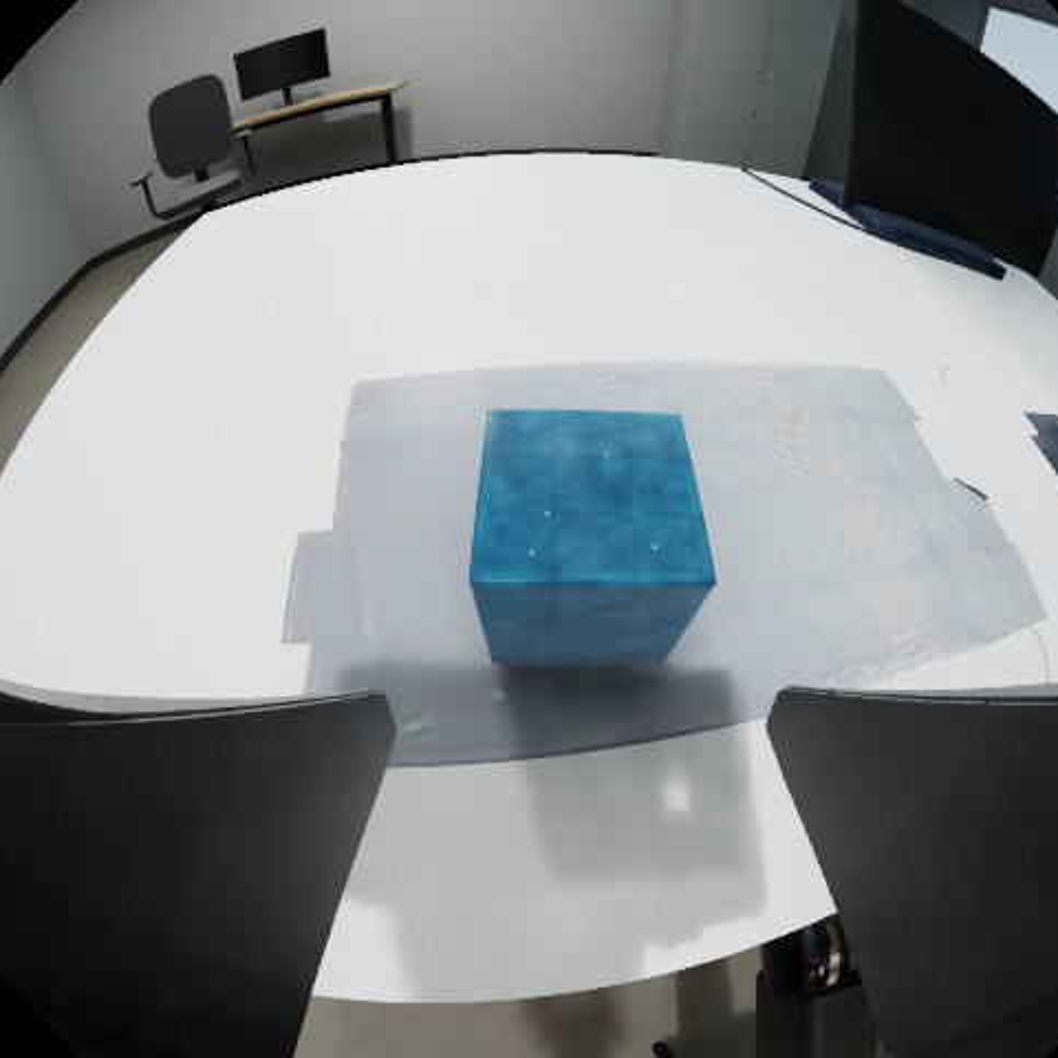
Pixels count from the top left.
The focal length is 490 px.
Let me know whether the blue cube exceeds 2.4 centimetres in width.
yes

